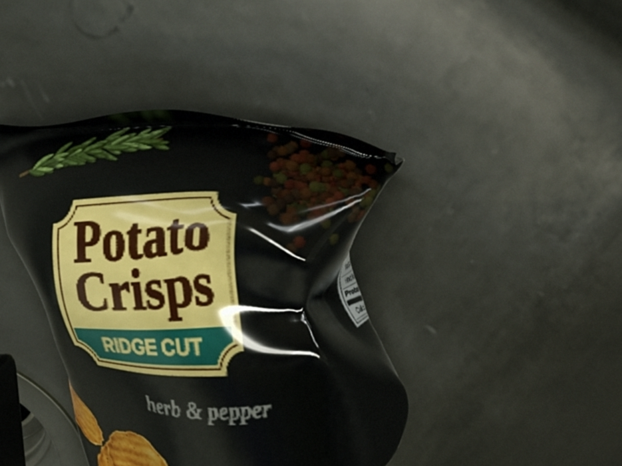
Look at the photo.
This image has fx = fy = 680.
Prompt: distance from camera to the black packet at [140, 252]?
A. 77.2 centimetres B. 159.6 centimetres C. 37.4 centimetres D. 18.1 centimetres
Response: D

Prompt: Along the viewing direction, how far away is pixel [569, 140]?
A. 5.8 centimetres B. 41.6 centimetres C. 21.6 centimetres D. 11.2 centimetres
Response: C

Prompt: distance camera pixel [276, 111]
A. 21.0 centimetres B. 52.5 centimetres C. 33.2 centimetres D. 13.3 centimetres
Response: A

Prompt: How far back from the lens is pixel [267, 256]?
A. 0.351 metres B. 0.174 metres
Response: B

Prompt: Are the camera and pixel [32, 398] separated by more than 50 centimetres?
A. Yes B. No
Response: B

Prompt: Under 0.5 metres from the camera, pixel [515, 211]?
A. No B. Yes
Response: B

